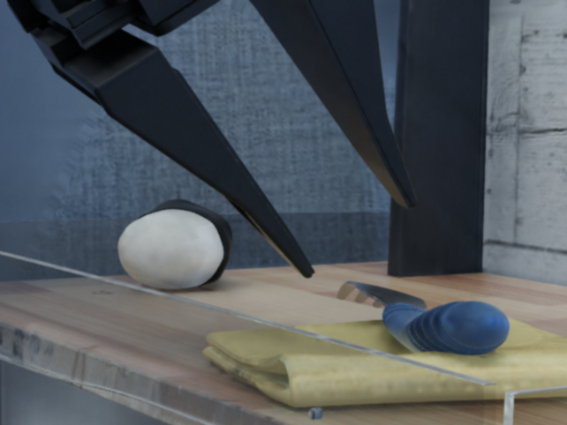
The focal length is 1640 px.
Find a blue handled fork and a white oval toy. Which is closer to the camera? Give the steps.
Blue handled fork: pixel (479, 330), depth ≈ 41.9 cm
White oval toy: pixel (188, 240), depth ≈ 66.2 cm
Comparison: 41.9 < 66.2
Closer: blue handled fork
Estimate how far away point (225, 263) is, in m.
0.680
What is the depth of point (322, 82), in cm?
47.4
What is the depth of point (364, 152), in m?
0.473
